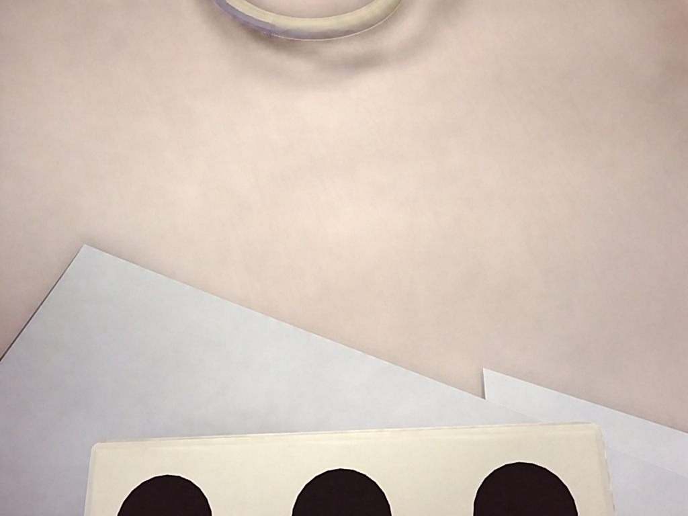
[request] How far away does point column 304, row 371 sit from the point where this was shot? Use m. Return JSON.
[reply] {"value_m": 0.216}
[request] Find the depth of the white paper sheet @ column 619, row 433. Use m. Return JSON.
[reply] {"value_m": 0.205}
[request] For this image, determine the depth of point column 322, row 272. Use m. Return JSON.
[reply] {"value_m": 0.229}
[request] distance camera point column 585, row 275
Use m. Return JSON.
[reply] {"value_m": 0.224}
